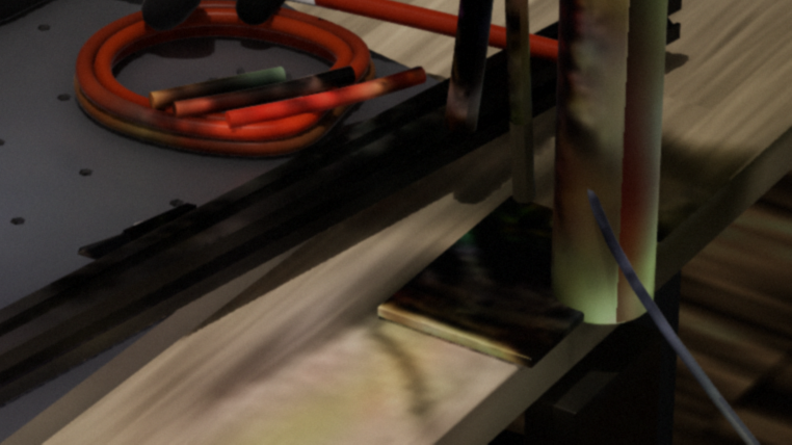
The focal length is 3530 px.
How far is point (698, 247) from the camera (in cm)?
125.6
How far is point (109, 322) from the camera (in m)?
1.152
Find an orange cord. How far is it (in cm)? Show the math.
Location: (308, 115)
Opposite edges: (94, 118), (360, 38)
Apparent span = sqrt((360 - 94)^2 + (118 - 38)^2) = 278 px
Physical span ≈ 10.6 cm
Depth = focal length * physical span / apparent span = 3530 * 10.6 / 278 = 134.6 cm
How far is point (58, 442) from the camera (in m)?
1.125
